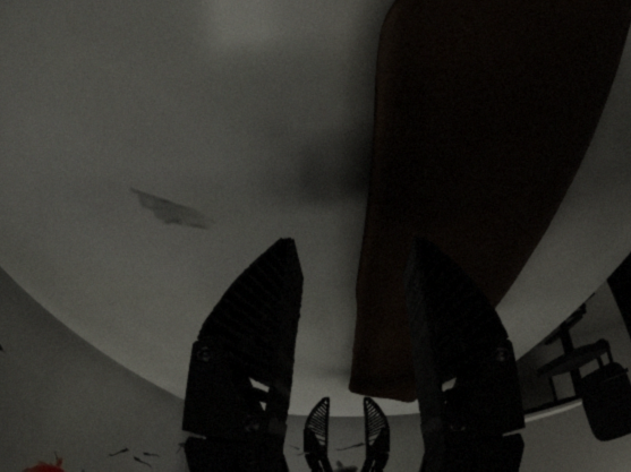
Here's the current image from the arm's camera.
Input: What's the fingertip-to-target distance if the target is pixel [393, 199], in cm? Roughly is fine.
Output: 3cm.
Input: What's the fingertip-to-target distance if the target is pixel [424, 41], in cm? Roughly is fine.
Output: 8cm.
